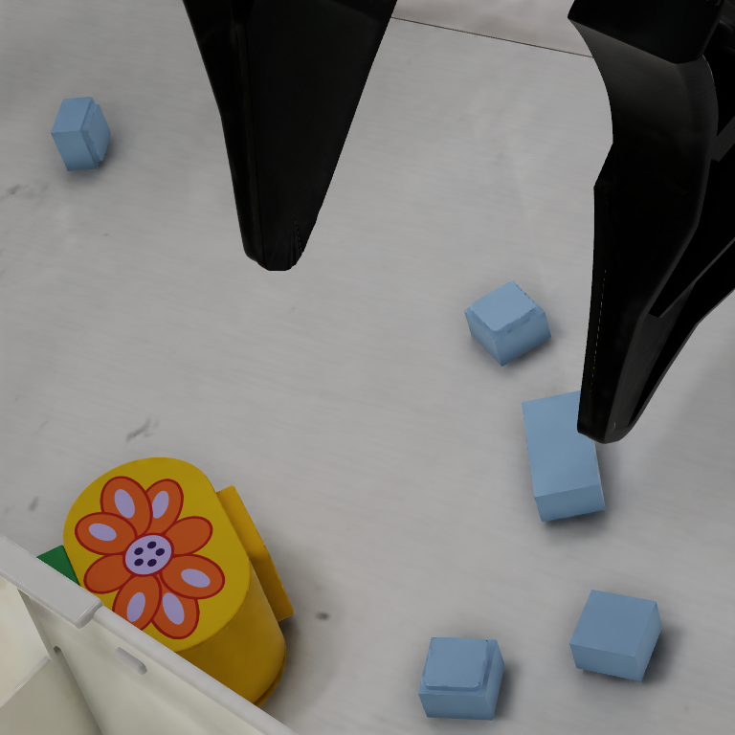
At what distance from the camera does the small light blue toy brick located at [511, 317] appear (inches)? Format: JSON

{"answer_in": 23.1}

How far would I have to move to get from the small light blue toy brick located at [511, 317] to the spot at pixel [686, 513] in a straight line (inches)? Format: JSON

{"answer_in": 3.0}

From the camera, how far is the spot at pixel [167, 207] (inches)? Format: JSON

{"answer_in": 26.4}

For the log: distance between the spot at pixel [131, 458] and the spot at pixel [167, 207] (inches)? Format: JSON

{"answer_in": 3.9}

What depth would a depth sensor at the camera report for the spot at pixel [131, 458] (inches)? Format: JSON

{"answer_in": 23.7}

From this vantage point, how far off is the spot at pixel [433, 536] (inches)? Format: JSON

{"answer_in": 22.0}

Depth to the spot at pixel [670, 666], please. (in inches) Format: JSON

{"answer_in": 20.3}

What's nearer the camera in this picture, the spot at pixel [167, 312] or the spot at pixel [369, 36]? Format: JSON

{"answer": "spot at pixel [369, 36]"}

